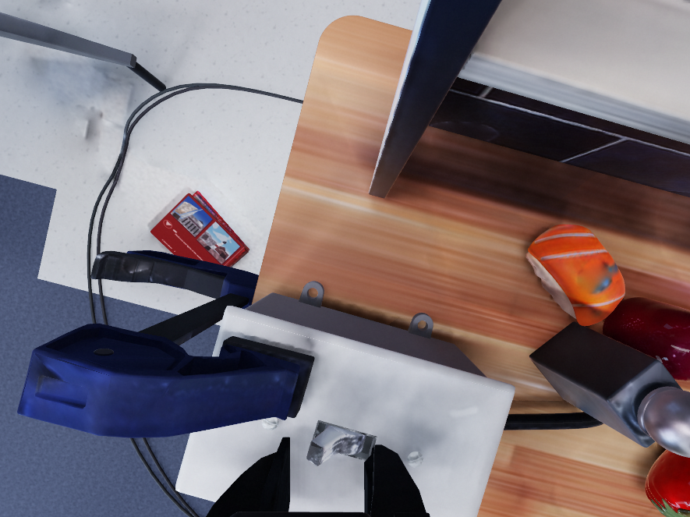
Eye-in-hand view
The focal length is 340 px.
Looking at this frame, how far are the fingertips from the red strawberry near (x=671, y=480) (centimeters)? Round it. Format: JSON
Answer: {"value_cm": 19}
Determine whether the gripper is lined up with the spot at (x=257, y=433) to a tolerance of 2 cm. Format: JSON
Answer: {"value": false}
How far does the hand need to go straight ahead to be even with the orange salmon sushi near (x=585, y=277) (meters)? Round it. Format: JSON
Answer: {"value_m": 0.05}
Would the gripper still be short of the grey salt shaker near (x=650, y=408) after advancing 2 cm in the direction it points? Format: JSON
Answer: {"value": false}
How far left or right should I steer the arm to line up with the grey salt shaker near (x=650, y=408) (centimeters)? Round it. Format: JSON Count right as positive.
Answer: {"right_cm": 13}
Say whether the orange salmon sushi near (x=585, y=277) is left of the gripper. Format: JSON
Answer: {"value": false}
